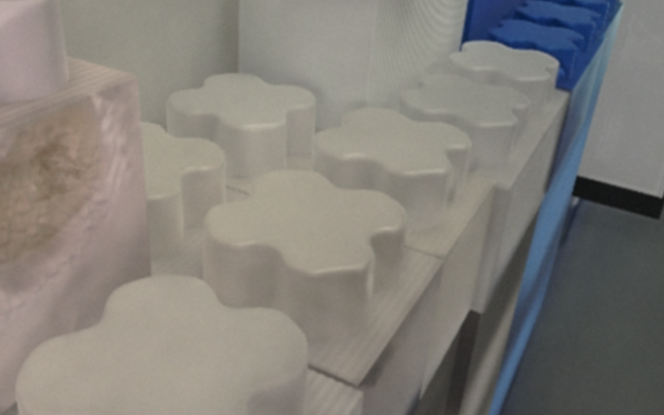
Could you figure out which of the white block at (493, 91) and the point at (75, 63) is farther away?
white block at (493, 91)
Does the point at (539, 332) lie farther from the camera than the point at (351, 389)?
yes
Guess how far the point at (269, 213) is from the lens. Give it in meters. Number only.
0.458
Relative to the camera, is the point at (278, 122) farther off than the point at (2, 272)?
yes
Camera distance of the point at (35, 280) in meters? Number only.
0.354
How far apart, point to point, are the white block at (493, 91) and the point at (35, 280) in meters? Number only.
0.505
